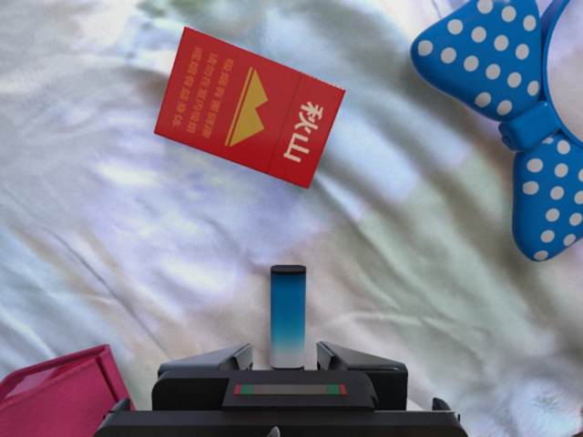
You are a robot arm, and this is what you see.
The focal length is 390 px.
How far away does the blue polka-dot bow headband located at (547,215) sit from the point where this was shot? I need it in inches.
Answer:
8.9 in
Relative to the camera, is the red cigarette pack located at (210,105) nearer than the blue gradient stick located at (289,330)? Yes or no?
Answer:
yes
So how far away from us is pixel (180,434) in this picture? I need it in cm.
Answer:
10.5 cm
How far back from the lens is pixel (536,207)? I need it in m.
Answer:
0.226 m
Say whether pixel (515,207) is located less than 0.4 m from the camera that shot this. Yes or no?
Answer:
yes
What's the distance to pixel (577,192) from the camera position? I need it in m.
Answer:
0.224 m
